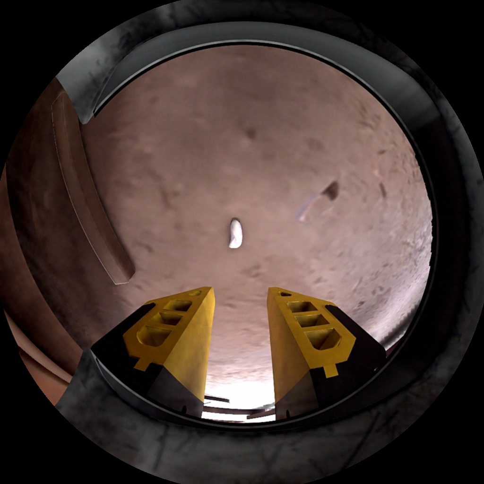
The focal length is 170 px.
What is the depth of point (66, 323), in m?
0.29
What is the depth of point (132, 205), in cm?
13.1
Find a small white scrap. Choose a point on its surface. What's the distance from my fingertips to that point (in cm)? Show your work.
Where the fingertips would meet: at (240, 294), depth ≈ 9.6 cm
Small white scrap: at (236, 229), depth ≈ 13.7 cm
Forward = object depth − fingertip depth = 13.7 − 9.6 = 4.1 cm
Right of the fingertips ≈ -0.4 cm
Down from the fingertips ≈ -4.0 cm
Straight-line distance = √(forward² + right² + down²) = √(4.1² + (-0.4)² + (-4.0)²) = 5.7 cm
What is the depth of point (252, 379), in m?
0.33
